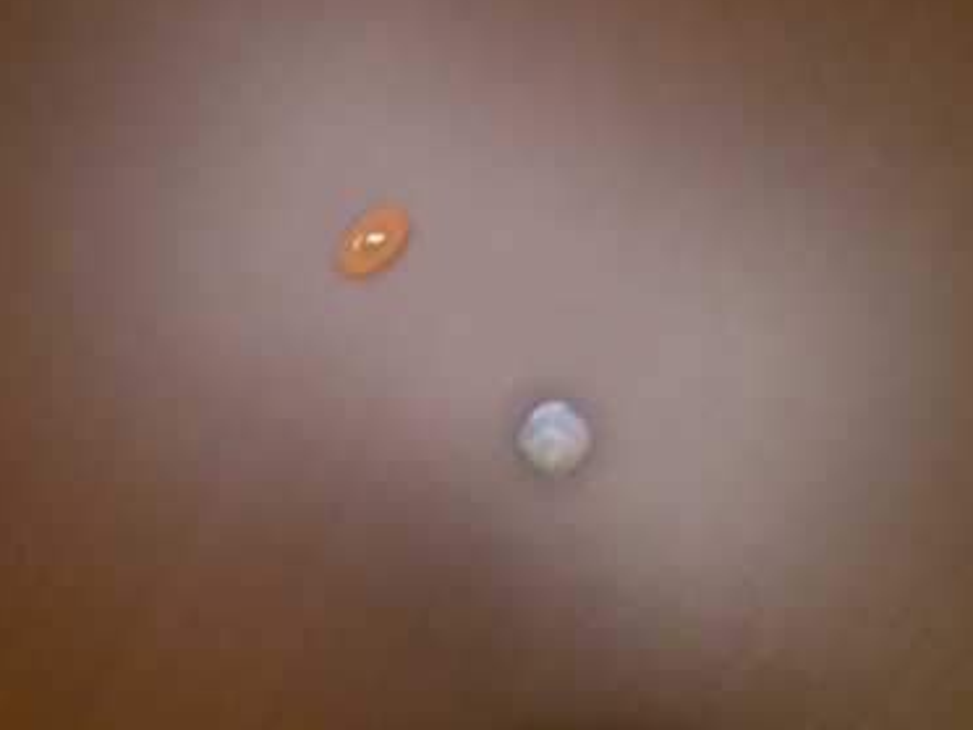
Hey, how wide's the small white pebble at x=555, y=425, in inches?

0.6 inches

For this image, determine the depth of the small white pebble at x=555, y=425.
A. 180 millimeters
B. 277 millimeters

B

